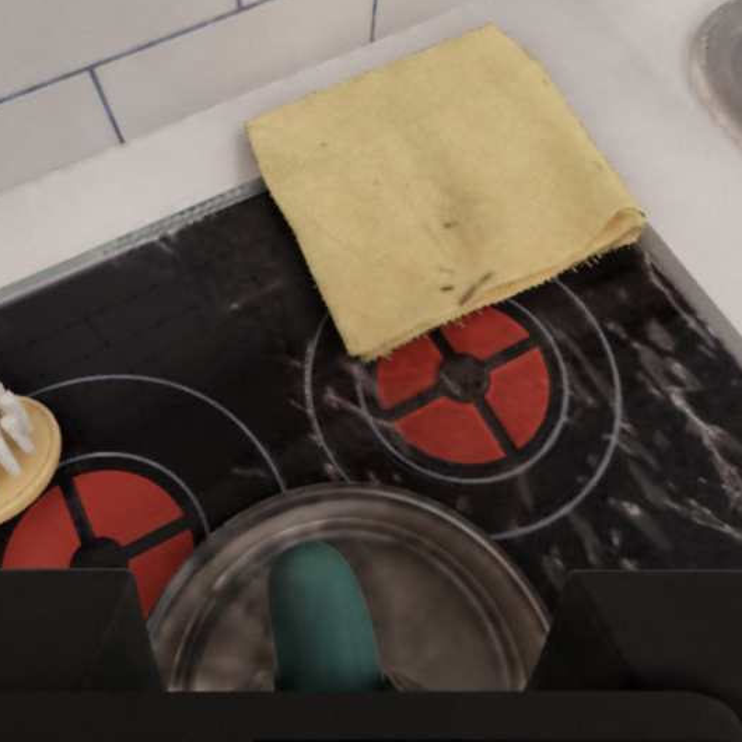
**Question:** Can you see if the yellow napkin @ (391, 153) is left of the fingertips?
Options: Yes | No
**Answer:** No

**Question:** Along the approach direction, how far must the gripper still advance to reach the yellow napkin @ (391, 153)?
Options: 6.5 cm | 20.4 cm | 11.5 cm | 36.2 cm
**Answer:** 11.5 cm

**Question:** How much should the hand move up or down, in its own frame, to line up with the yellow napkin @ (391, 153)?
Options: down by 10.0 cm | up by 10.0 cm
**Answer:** up by 10.0 cm

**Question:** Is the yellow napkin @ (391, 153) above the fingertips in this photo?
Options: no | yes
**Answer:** yes

